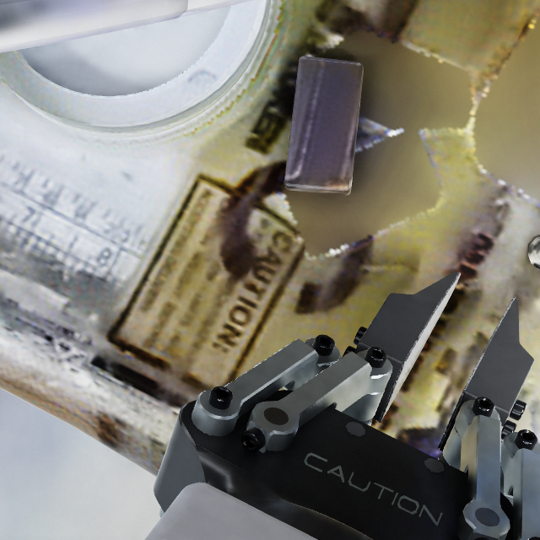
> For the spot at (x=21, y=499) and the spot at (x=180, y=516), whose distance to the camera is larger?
The spot at (x=21, y=499)
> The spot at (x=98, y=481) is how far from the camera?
63.3 cm
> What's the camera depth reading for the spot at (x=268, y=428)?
41.9 cm
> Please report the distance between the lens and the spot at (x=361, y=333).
48.5 cm
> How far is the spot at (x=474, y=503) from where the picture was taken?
41.8 cm
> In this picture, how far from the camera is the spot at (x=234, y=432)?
42.4 cm
